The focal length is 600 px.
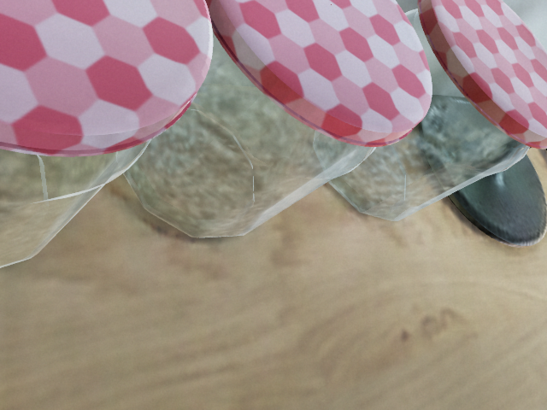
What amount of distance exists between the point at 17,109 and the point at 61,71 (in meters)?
0.014

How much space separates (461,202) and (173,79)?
0.841ft

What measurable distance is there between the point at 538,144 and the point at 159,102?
0.577 ft

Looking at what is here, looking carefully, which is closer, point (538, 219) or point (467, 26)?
point (467, 26)

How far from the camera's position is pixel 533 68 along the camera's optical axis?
0.267 meters

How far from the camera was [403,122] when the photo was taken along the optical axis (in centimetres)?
18.1

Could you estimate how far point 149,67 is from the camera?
5.20 inches

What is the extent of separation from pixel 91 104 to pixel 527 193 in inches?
13.79

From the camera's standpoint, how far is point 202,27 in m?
0.148

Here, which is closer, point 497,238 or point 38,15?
point 38,15

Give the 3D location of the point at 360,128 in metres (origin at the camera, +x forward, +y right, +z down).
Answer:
(0.168, 0.024, -0.021)

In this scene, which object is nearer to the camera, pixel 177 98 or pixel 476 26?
pixel 177 98

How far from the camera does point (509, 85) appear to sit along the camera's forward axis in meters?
0.242

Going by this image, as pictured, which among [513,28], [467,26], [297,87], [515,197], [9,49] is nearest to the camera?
[9,49]

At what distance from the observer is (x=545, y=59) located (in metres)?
0.281

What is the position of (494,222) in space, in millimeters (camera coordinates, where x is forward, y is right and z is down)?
(360, 132, 10)

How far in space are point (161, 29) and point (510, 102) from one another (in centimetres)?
15.1

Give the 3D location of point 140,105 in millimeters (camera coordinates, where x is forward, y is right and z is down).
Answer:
(124, -28, -21)

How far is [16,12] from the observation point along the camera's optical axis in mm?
119

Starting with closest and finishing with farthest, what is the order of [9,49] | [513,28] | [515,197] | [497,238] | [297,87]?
[9,49], [297,87], [513,28], [497,238], [515,197]

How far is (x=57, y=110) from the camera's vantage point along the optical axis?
112 mm

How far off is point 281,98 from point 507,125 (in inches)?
4.45

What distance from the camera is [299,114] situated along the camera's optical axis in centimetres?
16.4
